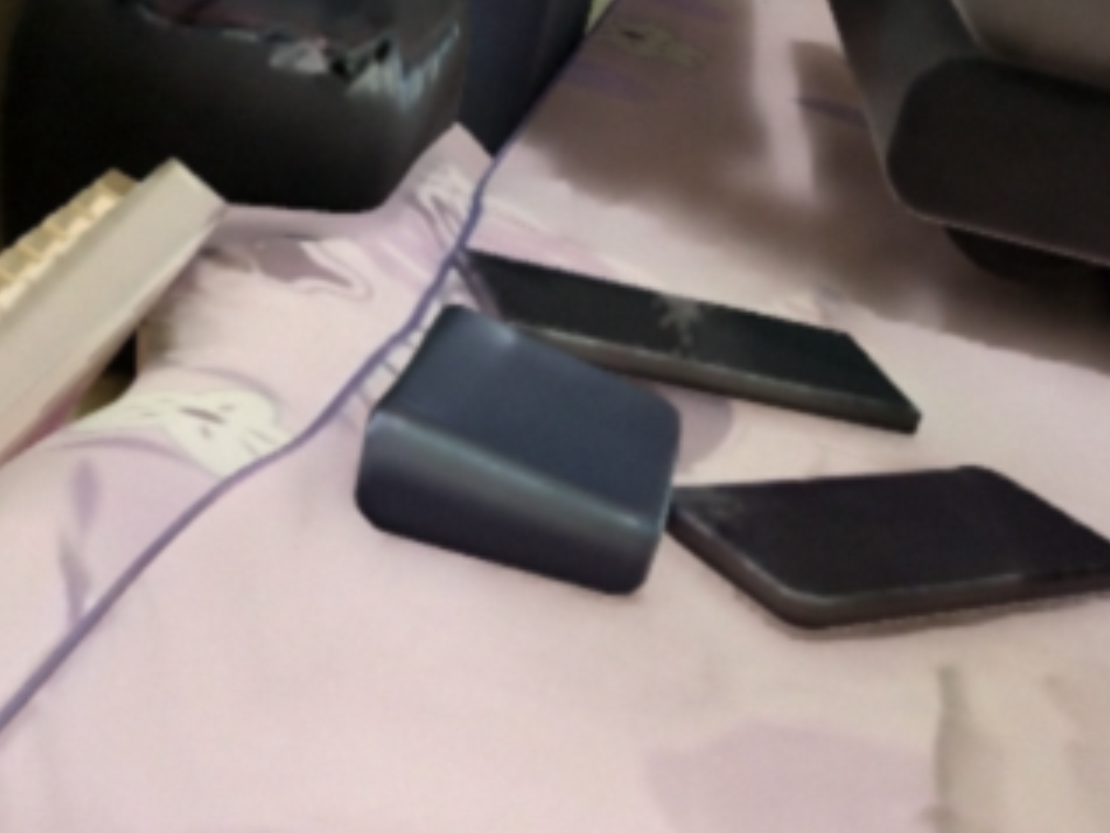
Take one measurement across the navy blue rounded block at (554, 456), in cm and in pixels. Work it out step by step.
Real size ≈ 9.2 cm
Edge pixels: (375, 405), (672, 490)
Apparent size = √((672 − 375)² + (490 − 405)²) = 309 px
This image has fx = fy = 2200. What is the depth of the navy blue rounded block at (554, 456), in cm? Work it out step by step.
Distance = focal length × real size / apparent size = 2200 × 9.2 / 309 = 65.5 cm
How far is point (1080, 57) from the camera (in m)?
0.890
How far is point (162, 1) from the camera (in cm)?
74.8
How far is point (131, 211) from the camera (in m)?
0.607
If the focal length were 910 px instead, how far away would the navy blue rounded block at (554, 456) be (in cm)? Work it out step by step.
Distance = focal length × real size / apparent size = 910 × 9.2 / 309 = 27.1 cm
